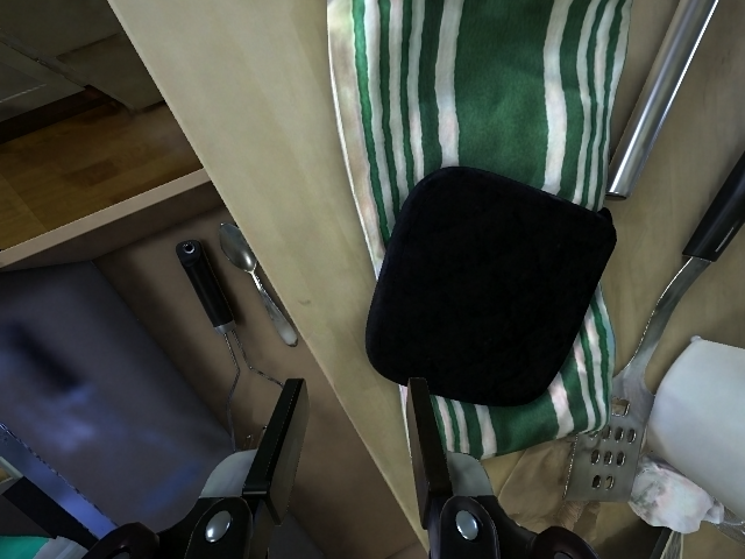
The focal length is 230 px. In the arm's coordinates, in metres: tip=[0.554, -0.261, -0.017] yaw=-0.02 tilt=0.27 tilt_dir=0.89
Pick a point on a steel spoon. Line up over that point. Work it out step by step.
Steel spoon: pixel (232, 248)
Where the gripper would land: (346, 320)
Error right in the image ≈ -0.142 m
Error up in the image ≈ 0.039 m
Image right, in the arm's axes = (cos(yaw), sin(yaw)) = (cos(-0.02), sin(-0.02)) = (1.000, -0.020)
Image up, in the arm's axes = (-sin(yaw), cos(yaw)) = (0.020, 1.000)
Move = error right × image right + error up × image up = -0.142 × (1.000, -0.020) + 0.039 × (0.020, 1.000) = (-0.141, 0.042) m
Goal = tip + move = (0.554, -0.261) + (-0.141, 0.042) = (0.413, -0.219) m
Length of the move = √((-0.141)² + 0.042²) = 0.147 m
Lined up before moving (within 0.02 m)? 0.147 ≥ 0.02, so no
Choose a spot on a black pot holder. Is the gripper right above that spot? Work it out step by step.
Black pot holder: pixel (480, 335)
Where the gripper would land: (346, 320)
Error right in the image ≈ 0.088 m
Error up in the image ≈ -0.004 m
Image right, in the arm's axes = (cos(yaw), sin(yaw)) = (cos(-0.02), sin(-0.02)) = (1.000, -0.020)
Image up, in the arm's axes = (-sin(yaw), cos(yaw)) = (0.020, 1.000)
Move = error right × image right + error up × image up = 0.088 × (1.000, -0.020) + (-0.004) × (0.020, 1.000) = (0.088, -0.006) m
Goal = tip + move = (0.554, -0.261) + (0.088, -0.006) = (0.642, -0.267) m
Length of the move = √(0.088² + (-0.006)²) = 0.088 m
Lined up (within 0.02 m)? 0.088 ≥ 0.02, so no
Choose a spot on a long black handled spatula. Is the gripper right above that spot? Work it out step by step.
Long black handled spatula: pixel (718, 230)
Where the gripper would land: (346, 320)
Error right in the image ≈ 0.309 m
Error up in the image ≈ 0.065 m
Image right, in the arm's axes = (cos(yaw), sin(yaw)) = (cos(-0.02), sin(-0.02)) = (1.000, -0.020)
Image up, in the arm's axes = (-sin(yaw), cos(yaw)) = (0.020, 1.000)
Move = error right × image right + error up × image up = 0.309 × (1.000, -0.020) + 0.065 × (0.020, 1.000) = (0.310, 0.059) m
Goal = tip + move = (0.554, -0.261) + (0.310, 0.059) = (0.864, -0.202) m
Length of the move = √(0.310² + 0.059²) = 0.316 m
Lined up (within 0.02 m)? 0.316 ≥ 0.02, so no
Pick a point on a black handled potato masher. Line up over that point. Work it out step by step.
Black handled potato masher: pixel (214, 296)
Where the gripper would land: (346, 320)
Error right in the image ≈ -0.163 m
Error up in the image ≈ -0.020 m, ignoring height (the point only appears above the landing spot because of the viewpoint)
Image right, in the arm's axes = (cos(yaw), sin(yaw)) = (cos(-0.02), sin(-0.02)) = (1.000, -0.020)
Image up, in the arm's axes = (-sin(yaw), cos(yaw)) = (0.020, 1.000)
Move = error right × image right + error up × image up = -0.163 × (1.000, -0.020) + (-0.020) × (0.020, 1.000) = (-0.163, -0.017) m
Goal = tip + move = (0.554, -0.261) + (-0.163, -0.017) = (0.391, -0.278) m
Length of the move = √((-0.163)² + (-0.017)²) = 0.164 m
Lined up before moving (within 0.02 m)? 0.164 ≥ 0.02, so no
